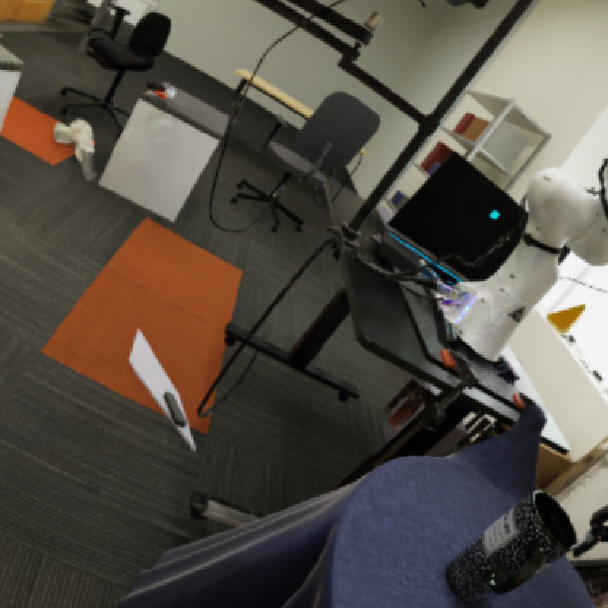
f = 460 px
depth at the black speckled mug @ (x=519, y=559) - 0.41 m
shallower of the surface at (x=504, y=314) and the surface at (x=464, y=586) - the surface at (x=464, y=586)
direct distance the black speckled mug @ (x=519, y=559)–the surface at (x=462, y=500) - 0.23 m
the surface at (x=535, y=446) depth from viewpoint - 0.76 m
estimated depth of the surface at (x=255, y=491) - 1.38 m
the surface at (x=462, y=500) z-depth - 0.65 m
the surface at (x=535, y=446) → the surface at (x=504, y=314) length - 0.26 m
